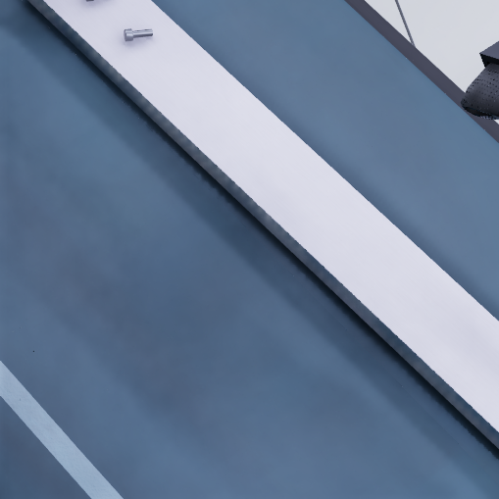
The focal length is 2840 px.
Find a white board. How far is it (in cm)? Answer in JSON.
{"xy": [178, 72], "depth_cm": 152.3}
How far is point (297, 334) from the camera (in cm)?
144.1
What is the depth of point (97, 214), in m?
1.483
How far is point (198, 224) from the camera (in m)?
1.481
